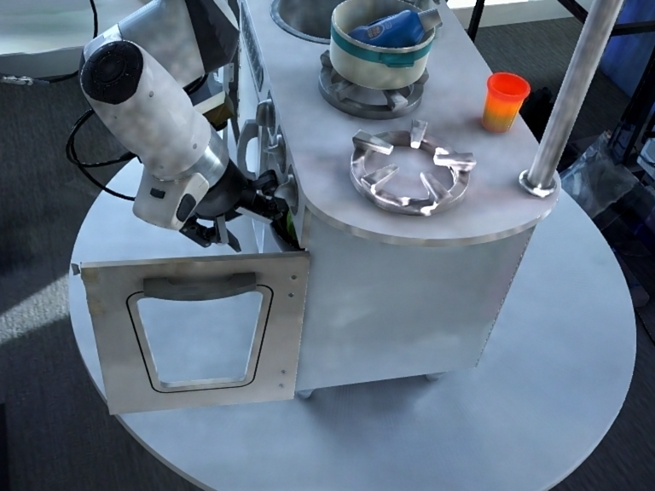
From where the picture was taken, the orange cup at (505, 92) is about 0.91 meters away.
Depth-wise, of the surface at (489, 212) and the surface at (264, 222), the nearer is the surface at (489, 212).
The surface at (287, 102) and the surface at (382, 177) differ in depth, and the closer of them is the surface at (382, 177).
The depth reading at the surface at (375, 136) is 0.86 meters.
